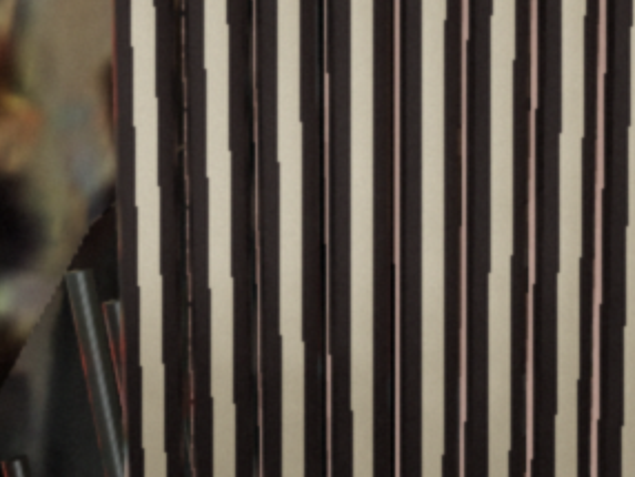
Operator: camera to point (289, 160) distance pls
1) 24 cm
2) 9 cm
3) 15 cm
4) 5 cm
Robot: 2
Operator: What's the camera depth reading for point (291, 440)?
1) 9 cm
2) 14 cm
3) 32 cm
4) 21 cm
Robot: 1
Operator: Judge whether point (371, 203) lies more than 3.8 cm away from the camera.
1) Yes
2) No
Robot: 1
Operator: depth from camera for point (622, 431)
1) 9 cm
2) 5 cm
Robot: 1
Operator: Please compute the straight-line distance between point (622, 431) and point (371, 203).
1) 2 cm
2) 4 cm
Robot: 1
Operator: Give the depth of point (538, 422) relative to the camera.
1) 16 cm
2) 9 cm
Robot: 2
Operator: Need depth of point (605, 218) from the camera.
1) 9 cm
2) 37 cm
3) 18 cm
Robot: 1
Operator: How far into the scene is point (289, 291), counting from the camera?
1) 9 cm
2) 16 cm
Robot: 1
